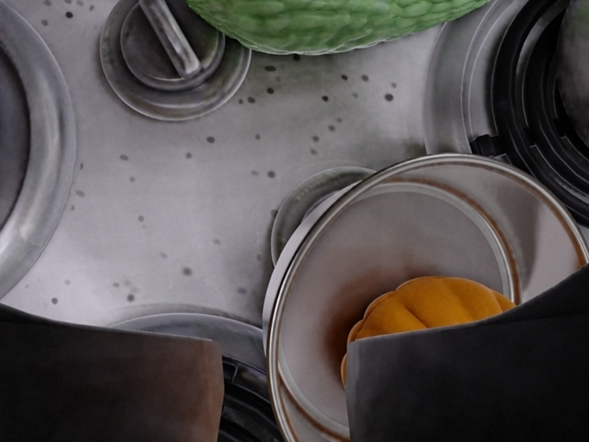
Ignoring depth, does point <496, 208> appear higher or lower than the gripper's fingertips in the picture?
Higher.
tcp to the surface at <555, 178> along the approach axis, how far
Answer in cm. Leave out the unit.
9.0
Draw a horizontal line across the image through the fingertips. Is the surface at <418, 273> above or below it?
Above.
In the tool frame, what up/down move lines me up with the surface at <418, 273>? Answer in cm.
2.3 down
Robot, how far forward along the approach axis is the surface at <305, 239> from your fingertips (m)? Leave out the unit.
0.033
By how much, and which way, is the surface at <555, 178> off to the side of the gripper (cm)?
8.8 right
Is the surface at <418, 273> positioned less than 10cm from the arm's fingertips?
Yes.
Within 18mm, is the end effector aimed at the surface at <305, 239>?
Yes.
